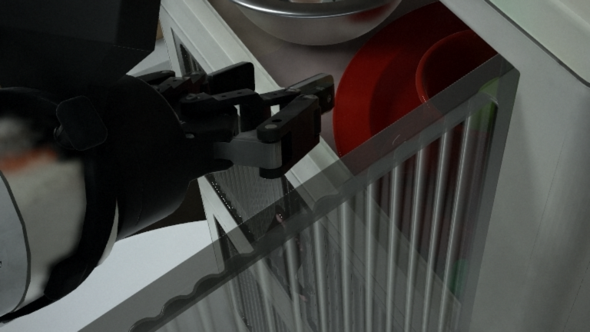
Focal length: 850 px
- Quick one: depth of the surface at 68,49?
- Roughly 0.337 m from the viewpoint.
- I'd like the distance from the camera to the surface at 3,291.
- That's 0.324 m.
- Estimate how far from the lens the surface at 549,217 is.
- I'd say 0.313 m.
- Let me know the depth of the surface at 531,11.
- I'd estimate 0.267 m.
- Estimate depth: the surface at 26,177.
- Roughly 0.322 m from the viewpoint.
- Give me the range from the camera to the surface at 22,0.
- Estimated at 0.350 m.
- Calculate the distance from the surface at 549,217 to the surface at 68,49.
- That's roughly 0.197 m.
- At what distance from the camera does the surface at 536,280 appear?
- I'd estimate 0.344 m.
